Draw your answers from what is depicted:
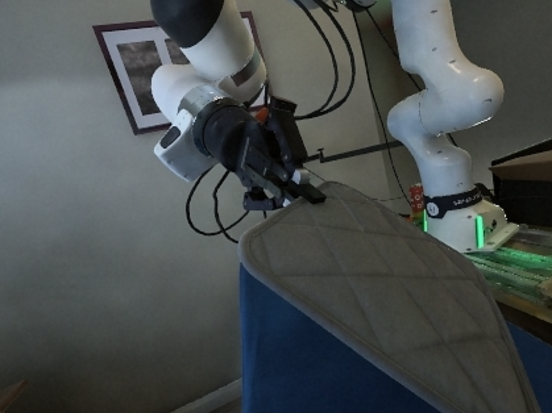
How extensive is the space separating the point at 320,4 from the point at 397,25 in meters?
0.347

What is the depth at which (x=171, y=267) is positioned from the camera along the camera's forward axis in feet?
4.033

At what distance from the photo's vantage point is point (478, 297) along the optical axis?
0.196 m

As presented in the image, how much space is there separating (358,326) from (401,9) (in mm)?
635

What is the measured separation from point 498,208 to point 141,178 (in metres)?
1.302

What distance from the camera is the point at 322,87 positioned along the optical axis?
126.8cm

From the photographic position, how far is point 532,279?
0.386 meters

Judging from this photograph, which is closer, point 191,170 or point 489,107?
point 191,170

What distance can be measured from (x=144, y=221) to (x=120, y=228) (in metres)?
0.097

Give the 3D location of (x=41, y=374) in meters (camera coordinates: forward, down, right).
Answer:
(1.180, 0.739, -0.998)

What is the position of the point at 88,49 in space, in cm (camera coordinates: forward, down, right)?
(108.7, -62.7, -72.7)

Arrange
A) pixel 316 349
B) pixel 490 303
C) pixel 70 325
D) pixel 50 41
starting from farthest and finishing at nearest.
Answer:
pixel 70 325 → pixel 50 41 → pixel 316 349 → pixel 490 303

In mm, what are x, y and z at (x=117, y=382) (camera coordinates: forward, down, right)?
(1240, 842, -727)

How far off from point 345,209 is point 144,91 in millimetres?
1177

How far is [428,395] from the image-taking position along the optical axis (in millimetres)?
114

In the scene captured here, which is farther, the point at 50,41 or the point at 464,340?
the point at 50,41

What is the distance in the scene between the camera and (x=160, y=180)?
1181 millimetres

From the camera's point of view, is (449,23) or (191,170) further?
(449,23)

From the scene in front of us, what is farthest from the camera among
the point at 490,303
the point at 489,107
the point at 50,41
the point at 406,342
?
the point at 50,41

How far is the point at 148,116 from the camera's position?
1.137 meters

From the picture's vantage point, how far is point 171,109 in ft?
1.195

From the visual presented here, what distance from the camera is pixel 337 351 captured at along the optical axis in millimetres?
306

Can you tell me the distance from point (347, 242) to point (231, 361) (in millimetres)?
1420
